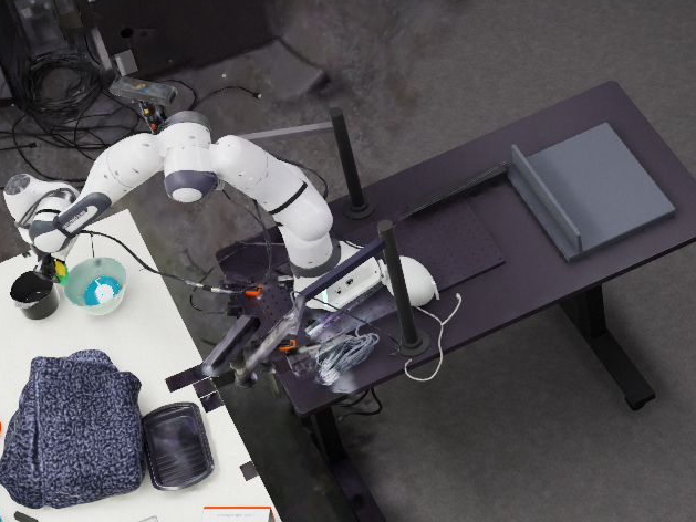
what is distance of the black ribbed tray @ (165, 450) to the camera
Measure in feet. Tell me briefly.
15.4 feet.
distance from camera to the light green bowl @ (87, 270)? Measure in feet. Tell me briefly.
Looks like 16.5 feet.
is the dark blue cloth @ (64, 403) closer than 20 feet to the camera
Reply YES or NO.
YES
How far away from the viewer does the black saucepan @ (44, 299) sit? Measure in feet. Tell me briefly.
I'd say 16.3 feet.
For this image, is point (298, 469) less than 26 feet away from the camera? Reply YES or NO.
YES
